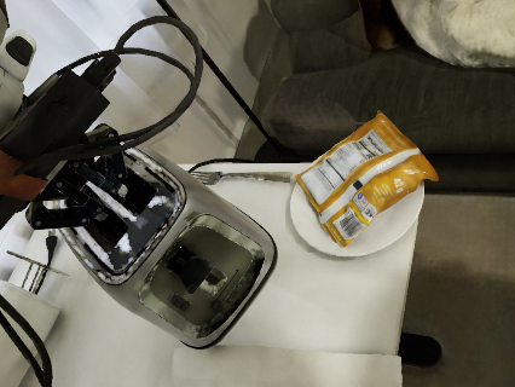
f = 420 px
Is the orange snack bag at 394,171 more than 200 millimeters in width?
No.
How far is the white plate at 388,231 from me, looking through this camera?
About 510 millimeters.
